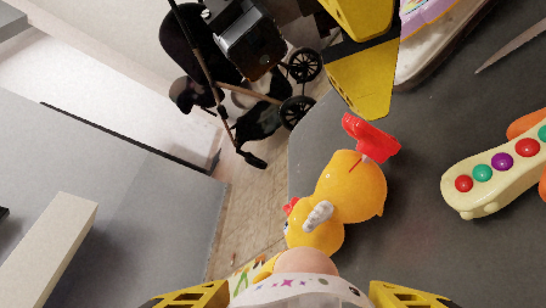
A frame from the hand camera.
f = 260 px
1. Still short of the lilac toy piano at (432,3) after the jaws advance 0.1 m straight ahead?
yes
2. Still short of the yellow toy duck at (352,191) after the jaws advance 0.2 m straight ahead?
no
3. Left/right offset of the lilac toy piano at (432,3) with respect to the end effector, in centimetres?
right by 15.0 cm
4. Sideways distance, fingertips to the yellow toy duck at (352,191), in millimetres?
right by 57 mm
